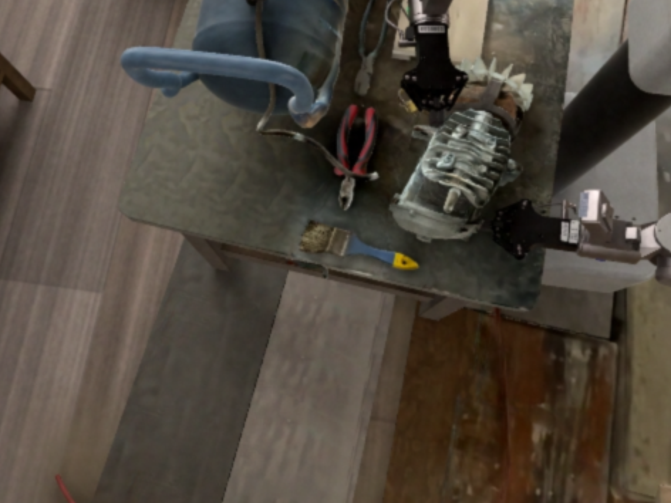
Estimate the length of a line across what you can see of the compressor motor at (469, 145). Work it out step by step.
True size ≈ 31.0 cm
Endpoints: (412, 231), (518, 73)
Apparent size = √((518 - 412)² + (231 - 73)²) = 190 px
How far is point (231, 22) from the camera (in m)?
0.83
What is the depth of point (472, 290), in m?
1.00
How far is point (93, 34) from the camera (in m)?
1.94
